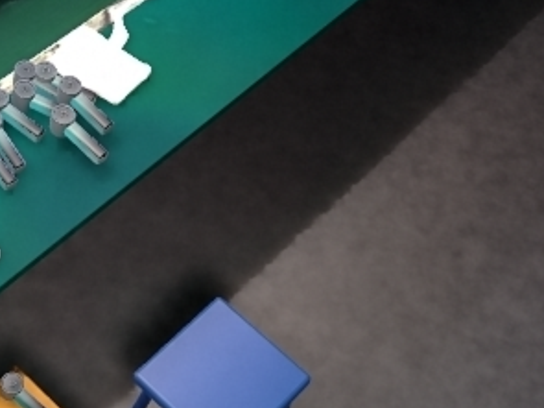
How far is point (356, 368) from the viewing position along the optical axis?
2.875 meters

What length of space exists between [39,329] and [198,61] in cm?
88.6

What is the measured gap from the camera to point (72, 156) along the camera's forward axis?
2191 millimetres

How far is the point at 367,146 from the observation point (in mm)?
3303

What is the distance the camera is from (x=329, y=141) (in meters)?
3.288

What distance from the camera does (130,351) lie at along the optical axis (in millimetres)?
2773

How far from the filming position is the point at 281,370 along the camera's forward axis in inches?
91.39

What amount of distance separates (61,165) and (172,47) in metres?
0.422

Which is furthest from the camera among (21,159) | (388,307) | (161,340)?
(388,307)

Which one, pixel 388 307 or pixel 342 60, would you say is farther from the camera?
pixel 342 60

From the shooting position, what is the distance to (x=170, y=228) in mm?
3008

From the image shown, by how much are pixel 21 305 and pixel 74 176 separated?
75.6cm

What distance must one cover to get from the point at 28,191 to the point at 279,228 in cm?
109.4

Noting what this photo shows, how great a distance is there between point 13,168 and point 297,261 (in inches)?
44.20

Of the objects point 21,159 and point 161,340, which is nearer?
point 21,159

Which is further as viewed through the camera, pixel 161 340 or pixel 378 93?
pixel 378 93

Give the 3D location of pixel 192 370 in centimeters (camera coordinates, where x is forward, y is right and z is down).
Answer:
(228.0, -17.5, 36.7)

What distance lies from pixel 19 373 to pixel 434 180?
154.8 cm

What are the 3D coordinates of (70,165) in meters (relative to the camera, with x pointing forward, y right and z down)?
(2.177, -0.426, -0.083)

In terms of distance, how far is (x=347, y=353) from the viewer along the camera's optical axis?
2.894 m

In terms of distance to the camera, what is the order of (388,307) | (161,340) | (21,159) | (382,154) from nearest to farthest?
(21,159)
(161,340)
(388,307)
(382,154)

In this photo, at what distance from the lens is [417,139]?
3356mm

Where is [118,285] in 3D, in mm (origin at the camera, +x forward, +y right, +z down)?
(2876, -428, 227)
